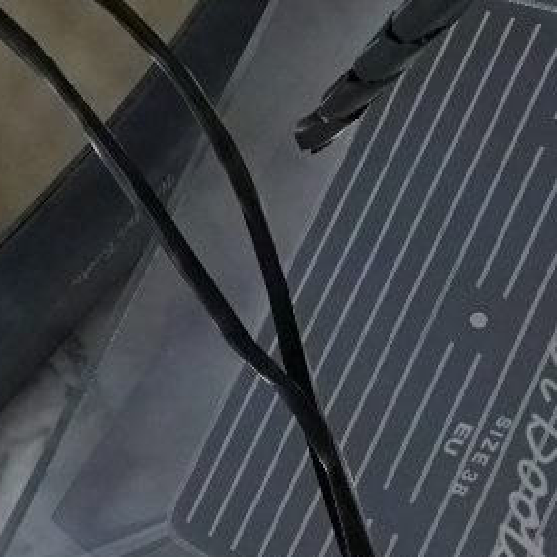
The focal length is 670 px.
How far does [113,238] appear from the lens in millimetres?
272

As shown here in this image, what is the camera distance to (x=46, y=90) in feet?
1.12

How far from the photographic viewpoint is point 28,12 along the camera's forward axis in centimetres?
35.3

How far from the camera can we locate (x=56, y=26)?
13.69 inches

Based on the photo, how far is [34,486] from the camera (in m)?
0.14

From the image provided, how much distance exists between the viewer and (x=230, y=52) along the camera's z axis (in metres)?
0.24

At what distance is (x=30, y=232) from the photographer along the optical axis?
208 millimetres
